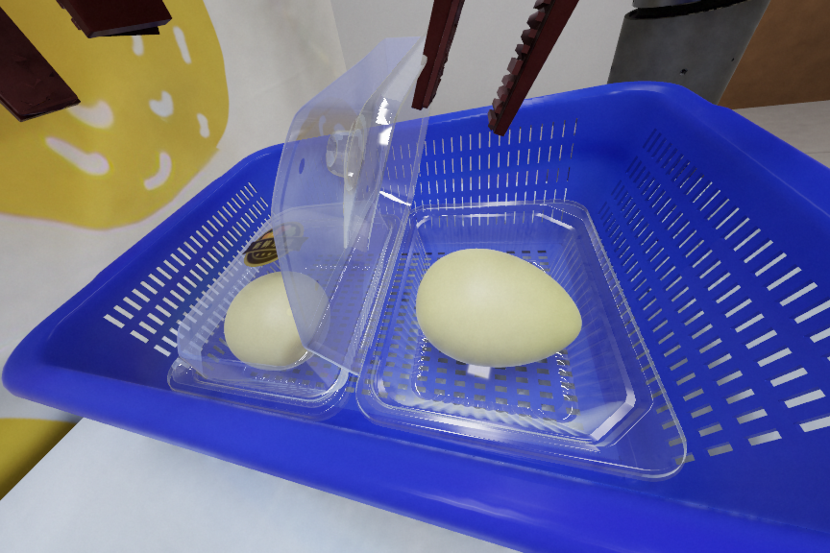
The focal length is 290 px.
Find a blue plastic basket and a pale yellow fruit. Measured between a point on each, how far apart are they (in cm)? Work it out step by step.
Blue plastic basket: pixel (412, 479), depth ≈ 6.8 cm
Pale yellow fruit: pixel (496, 304), depth ≈ 14.5 cm
Offset across the image ≈ 6.2 cm
Depth offset = 14.5 − 6.8 = 7.7 cm
Distance = √(offset across the image² + depth offset²) = √(6.2² + 7.7²) = 9.9 cm
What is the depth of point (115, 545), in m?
0.173
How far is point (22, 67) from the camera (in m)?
0.109
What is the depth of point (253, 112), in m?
0.372
